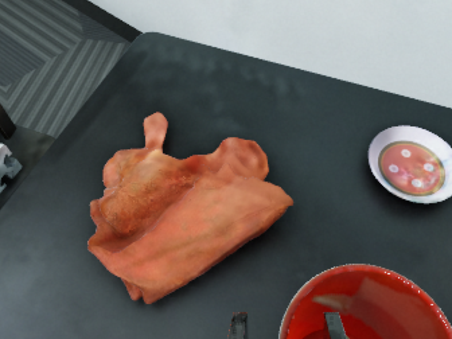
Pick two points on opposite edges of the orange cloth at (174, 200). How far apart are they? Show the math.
Real size ~ 15.4 cm
Edge pixels: (103, 263), (246, 139)
Size in pixels = sqrt((246 - 103)**2 + (263 - 139)**2) = 189 px
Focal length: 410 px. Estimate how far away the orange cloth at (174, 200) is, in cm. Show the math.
Depth = focal length * real size / size in pixels = 410 * 15.4 / 189 = 33.4 cm
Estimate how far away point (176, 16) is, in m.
1.380
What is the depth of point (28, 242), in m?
0.331
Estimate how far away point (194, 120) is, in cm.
41.7
